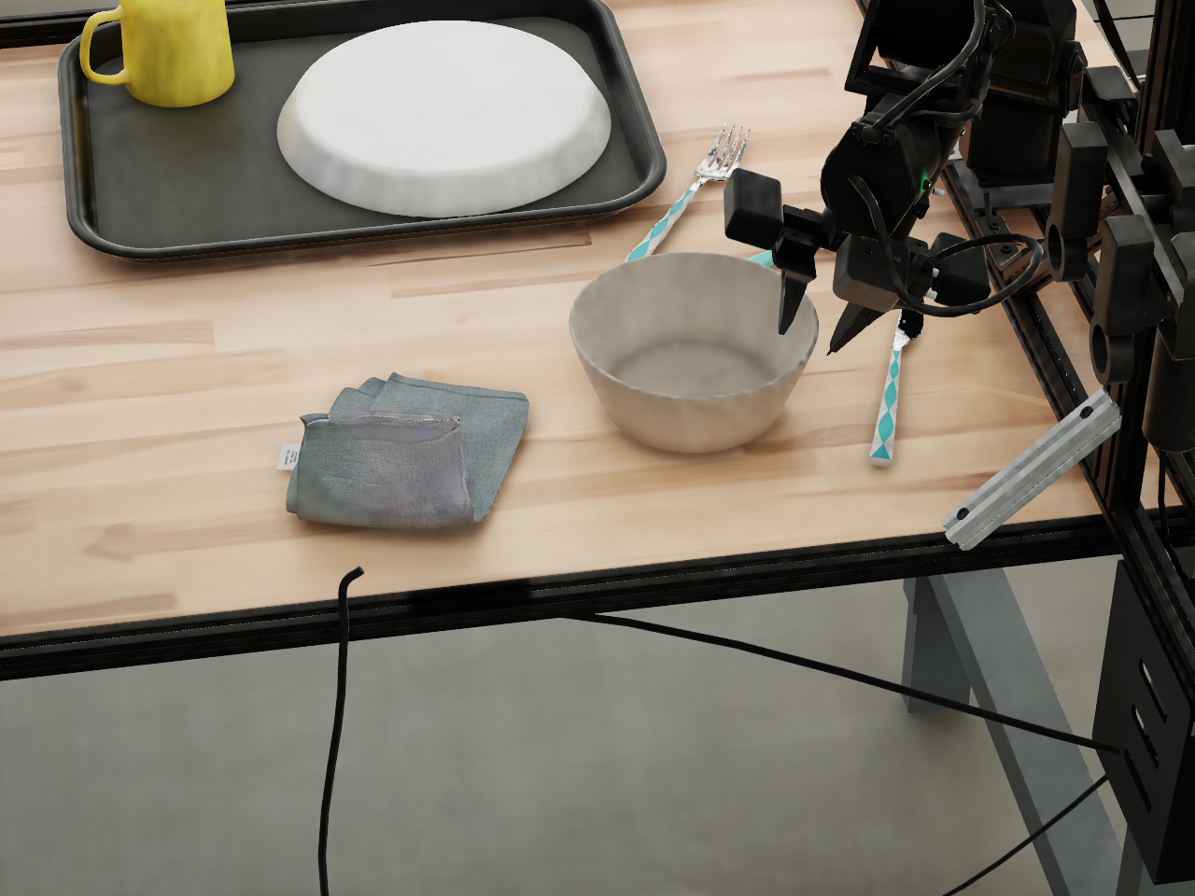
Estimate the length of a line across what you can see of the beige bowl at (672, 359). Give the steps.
Real size ~ 16.1 cm
Edges: (576, 352), (811, 352)
Size in pixels = 811 - 576 = 235 px
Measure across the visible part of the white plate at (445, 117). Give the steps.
Real size ~ 25.7 cm
Edges: (278, 119), (610, 119)
Size in pixels = 610 - 278 = 332 px
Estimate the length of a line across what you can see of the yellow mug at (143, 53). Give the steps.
Real size ~ 11.8 cm
Edges: (80, 53), (231, 53)
Size in pixels = 231 - 80 = 151 px
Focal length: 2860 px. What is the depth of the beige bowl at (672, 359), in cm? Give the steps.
Distance = focal length * real size / size in pixels = 2860 * 16.1 / 235 = 195.9 cm
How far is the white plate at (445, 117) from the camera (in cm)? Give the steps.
Distance = focal length * real size / size in pixels = 2860 * 25.7 / 332 = 221.4 cm
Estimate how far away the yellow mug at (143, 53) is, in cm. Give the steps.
Distance = focal length * real size / size in pixels = 2860 * 11.8 / 151 = 223.5 cm
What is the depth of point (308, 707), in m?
2.938
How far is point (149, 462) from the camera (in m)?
1.916
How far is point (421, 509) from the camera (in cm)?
183.6
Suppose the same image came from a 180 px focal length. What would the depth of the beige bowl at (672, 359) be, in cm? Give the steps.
Distance = focal length * real size / size in pixels = 180 * 16.1 / 235 = 12.3 cm
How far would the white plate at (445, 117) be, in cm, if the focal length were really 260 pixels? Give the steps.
Distance = focal length * real size / size in pixels = 260 * 25.7 / 332 = 20.1 cm
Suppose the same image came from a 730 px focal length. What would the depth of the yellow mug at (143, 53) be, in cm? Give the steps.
Distance = focal length * real size / size in pixels = 730 * 11.8 / 151 = 57.0 cm
